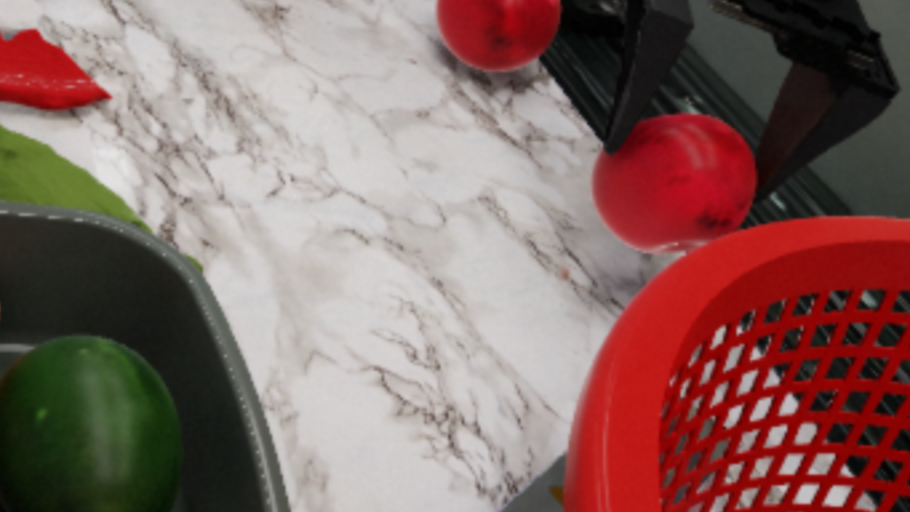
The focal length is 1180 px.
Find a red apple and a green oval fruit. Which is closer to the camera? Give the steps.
Red apple: pixel (695, 182), depth ≈ 55.9 cm
Green oval fruit: pixel (46, 436), depth ≈ 37.3 cm
Depths: 37.3 < 55.9
Closer: green oval fruit
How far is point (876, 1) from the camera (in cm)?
116.0
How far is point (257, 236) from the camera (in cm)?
58.9
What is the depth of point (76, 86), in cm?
63.7
